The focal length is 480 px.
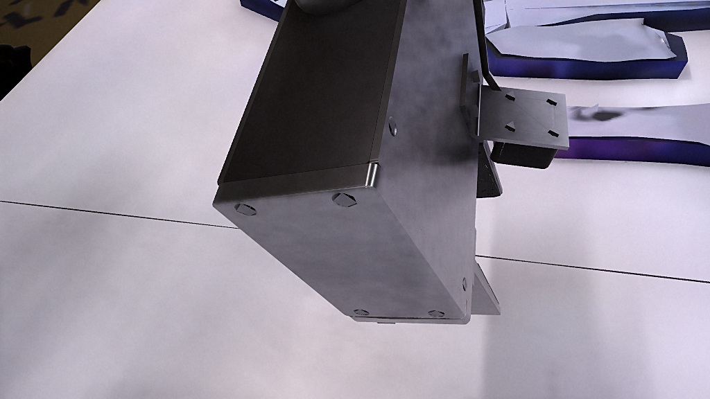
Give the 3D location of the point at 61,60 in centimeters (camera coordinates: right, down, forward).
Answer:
(-35.1, -16.6, 57.1)

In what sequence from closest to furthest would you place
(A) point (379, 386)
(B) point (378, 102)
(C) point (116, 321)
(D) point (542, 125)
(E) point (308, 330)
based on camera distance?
(B) point (378, 102) → (D) point (542, 125) → (A) point (379, 386) → (E) point (308, 330) → (C) point (116, 321)

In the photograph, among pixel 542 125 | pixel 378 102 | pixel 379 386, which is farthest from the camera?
pixel 379 386

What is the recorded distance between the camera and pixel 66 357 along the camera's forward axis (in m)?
0.326

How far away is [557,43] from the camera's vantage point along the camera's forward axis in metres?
0.441

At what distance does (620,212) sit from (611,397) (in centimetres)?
13.6

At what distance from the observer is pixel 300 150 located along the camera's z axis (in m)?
0.111

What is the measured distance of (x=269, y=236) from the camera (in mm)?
125

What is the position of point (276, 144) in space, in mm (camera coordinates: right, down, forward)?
(-19, -13, 116)

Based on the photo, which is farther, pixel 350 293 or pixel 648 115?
pixel 648 115

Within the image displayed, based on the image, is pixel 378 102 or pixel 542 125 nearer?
pixel 378 102

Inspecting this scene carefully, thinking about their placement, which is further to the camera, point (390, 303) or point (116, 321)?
point (116, 321)

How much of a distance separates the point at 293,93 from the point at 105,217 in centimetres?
34.2

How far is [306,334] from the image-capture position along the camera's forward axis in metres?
0.316

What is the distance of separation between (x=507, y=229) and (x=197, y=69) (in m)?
0.373

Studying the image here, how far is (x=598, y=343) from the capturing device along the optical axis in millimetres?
290

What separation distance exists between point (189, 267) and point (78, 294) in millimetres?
84

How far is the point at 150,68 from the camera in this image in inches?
21.17

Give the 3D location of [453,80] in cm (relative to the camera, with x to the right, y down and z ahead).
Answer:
(3.4, -4.1, 16.5)

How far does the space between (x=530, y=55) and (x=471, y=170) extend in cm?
30.7

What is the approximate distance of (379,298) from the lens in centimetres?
15.0

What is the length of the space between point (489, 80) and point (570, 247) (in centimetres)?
19.0

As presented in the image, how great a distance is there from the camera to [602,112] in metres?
0.376
